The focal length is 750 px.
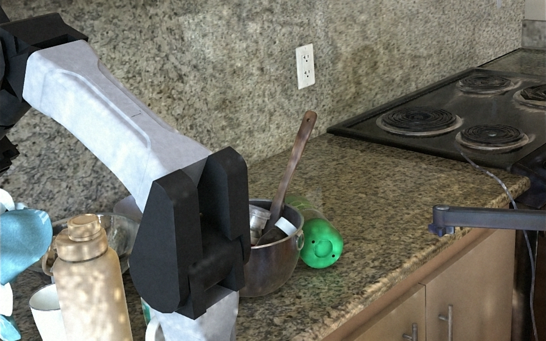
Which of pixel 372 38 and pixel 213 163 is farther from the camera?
pixel 372 38

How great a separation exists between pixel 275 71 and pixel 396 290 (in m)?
0.704

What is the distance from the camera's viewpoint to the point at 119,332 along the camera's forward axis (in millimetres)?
1065

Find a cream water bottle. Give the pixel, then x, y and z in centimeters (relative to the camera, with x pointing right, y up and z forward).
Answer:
(102, 302), at (-23.5, -18.2, 103.4)

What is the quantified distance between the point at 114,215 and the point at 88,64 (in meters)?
0.861

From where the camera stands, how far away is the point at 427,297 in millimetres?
1519

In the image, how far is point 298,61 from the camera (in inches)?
77.31

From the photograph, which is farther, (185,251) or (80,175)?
(80,175)

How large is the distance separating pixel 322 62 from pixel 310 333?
1.017 meters

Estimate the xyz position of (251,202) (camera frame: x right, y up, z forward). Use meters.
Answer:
(-0.039, -0.059, 1.385)

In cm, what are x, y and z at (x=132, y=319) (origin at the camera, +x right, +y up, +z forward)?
(-23.8, -25.2, 126.6)

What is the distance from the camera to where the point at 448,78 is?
247.5 centimetres

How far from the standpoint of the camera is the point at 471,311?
168.7 cm

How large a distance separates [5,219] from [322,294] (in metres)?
0.631

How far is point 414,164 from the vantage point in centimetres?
182.6

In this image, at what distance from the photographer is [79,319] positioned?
103.6cm

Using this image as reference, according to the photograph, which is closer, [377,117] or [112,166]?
[112,166]

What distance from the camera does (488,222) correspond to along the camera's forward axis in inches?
41.02
